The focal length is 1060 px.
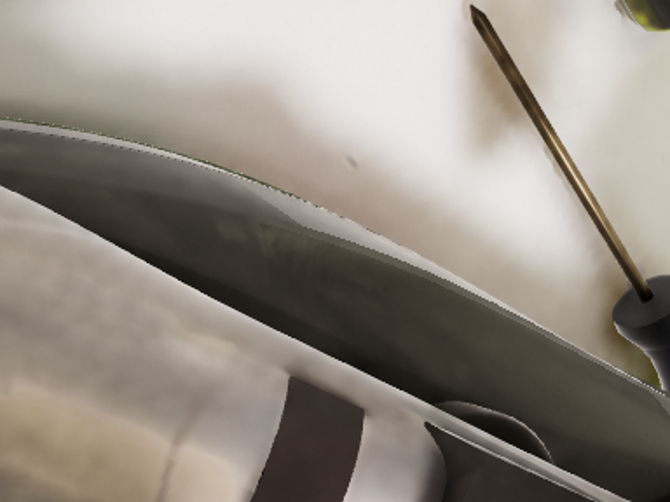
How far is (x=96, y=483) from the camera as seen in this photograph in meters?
0.129

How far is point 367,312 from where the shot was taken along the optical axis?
0.205 meters

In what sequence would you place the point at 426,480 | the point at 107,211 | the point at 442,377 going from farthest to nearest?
the point at 442,377
the point at 107,211
the point at 426,480

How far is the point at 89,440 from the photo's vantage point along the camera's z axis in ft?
0.424

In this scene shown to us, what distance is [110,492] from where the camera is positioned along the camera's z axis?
0.129 meters

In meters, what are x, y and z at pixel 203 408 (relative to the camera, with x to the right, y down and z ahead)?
(-0.016, 0.019, 0.129)

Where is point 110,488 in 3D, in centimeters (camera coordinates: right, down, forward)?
(-2.7, 2.9, 12.9)

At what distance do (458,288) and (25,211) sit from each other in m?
0.106

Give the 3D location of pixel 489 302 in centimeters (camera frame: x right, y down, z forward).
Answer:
(3.4, 1.1, 23.4)

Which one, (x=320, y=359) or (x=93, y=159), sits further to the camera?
(x=93, y=159)

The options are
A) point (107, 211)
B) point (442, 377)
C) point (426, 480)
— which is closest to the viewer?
point (426, 480)

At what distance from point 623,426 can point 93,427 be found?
149 mm

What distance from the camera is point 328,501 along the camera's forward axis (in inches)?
4.93

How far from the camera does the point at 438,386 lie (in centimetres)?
20.8

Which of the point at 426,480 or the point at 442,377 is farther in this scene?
the point at 442,377

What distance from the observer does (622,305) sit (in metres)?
0.311

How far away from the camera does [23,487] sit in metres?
0.132

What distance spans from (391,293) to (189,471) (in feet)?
0.304

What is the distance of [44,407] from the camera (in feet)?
0.429

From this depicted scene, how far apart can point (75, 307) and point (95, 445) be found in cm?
1.8

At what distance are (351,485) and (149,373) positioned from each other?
0.028 meters

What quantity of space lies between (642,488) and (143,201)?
0.424 ft

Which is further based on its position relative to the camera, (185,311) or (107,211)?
(107,211)
